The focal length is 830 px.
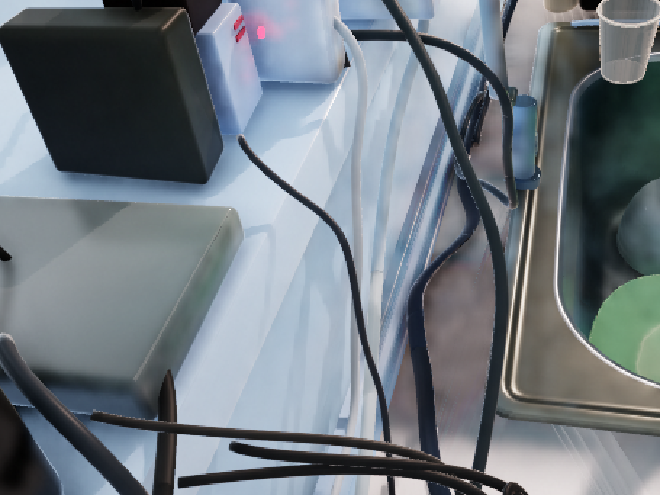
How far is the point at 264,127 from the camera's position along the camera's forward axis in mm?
468

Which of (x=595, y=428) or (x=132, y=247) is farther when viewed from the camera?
(x=595, y=428)

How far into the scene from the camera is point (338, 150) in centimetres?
48.4

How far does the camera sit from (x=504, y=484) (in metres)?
0.31

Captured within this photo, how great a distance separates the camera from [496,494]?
548mm

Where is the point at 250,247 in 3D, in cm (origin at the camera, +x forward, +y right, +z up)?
(39.3, -3.7, 0.0)

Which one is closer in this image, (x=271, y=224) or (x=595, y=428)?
(x=271, y=224)

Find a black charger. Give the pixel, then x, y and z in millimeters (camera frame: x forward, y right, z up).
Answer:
[71,79], at (411, -125, 82)

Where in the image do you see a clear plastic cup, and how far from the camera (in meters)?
[630,29], 0.828 meters

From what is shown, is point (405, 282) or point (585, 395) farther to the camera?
point (405, 282)

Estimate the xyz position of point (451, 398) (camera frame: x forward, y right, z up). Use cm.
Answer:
(61.0, 9.0, -11.2)

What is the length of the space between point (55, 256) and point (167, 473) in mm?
123

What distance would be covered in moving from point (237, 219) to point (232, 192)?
4.6cm

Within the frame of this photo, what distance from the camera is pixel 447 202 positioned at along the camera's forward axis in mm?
777

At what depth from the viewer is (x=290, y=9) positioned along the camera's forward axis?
18.06 inches

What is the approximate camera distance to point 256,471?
29.6 cm

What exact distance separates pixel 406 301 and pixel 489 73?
0.23m

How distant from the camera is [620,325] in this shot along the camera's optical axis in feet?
2.74

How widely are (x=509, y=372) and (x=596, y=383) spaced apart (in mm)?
63
